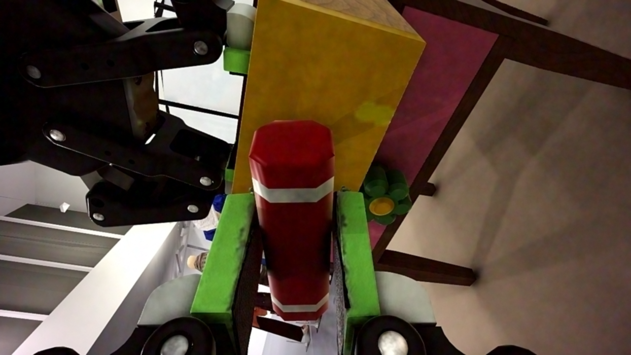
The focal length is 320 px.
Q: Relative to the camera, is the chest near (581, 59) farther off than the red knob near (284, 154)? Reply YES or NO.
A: YES
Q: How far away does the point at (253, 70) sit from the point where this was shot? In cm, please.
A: approximately 10.5cm
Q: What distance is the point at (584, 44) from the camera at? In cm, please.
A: approximately 16.8cm
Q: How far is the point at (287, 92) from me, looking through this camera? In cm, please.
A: approximately 10.9cm
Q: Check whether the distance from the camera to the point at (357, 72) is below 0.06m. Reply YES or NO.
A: NO
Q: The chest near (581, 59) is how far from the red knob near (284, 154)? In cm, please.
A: approximately 19.2cm
